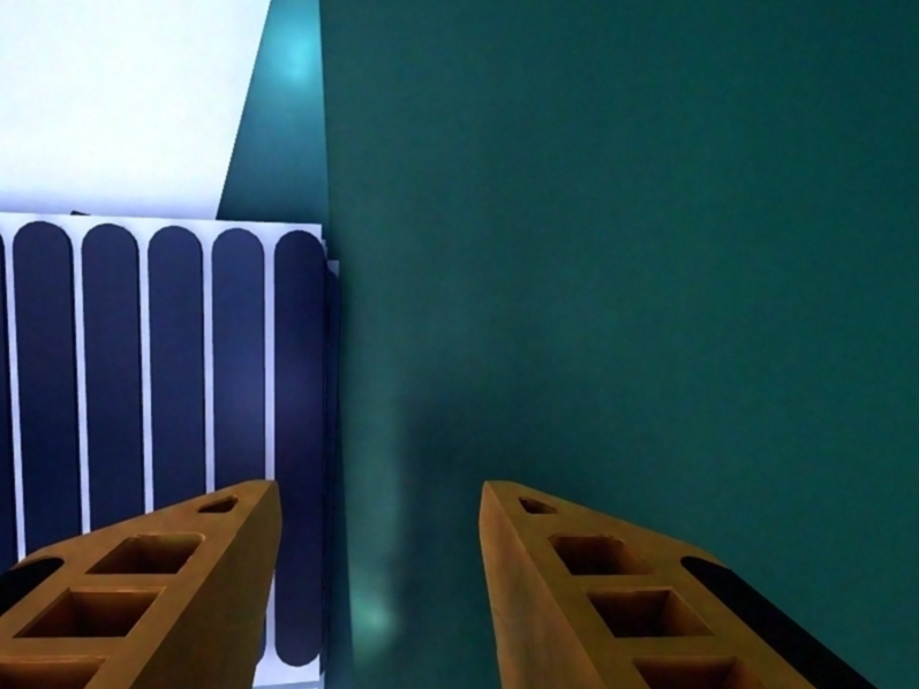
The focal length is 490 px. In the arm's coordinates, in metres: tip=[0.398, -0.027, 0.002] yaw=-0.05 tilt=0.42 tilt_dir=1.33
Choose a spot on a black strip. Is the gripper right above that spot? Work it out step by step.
Black strip: at (302, 311)
Spot straight below the gripper: (369, 437)
Gap right in the image ≈ -0.017 m
Gap up in the image ≈ 0.035 m
Image right, in the arm's axes = (cos(yaw), sin(yaw)) = (cos(-0.05), sin(-0.05)) = (0.999, -0.050)
Image up, in the arm's axes = (-sin(yaw), cos(yaw)) = (0.050, 0.999)
Move = gap right * image right + gap up * image up = -0.017 * (0.999, -0.050) + 0.035 * (0.050, 0.999) = (-0.015, 0.036) m
Target = tip + move = (0.398, -0.027) + (-0.015, 0.036) = (0.383, 0.009) m
Distance to move = sqrt((-0.015)^2 + 0.036^2) = 0.039 m
Lined up (within 0.02 m)? 0.039 >= 0.02, so no
